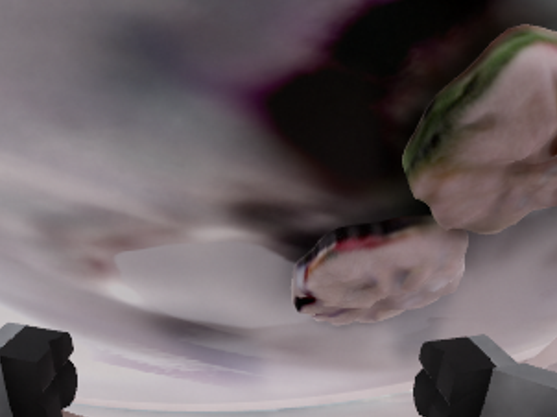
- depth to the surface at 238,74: 0.095 metres
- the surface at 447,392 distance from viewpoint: 0.075 metres
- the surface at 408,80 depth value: 0.099 metres
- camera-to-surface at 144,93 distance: 0.097 metres
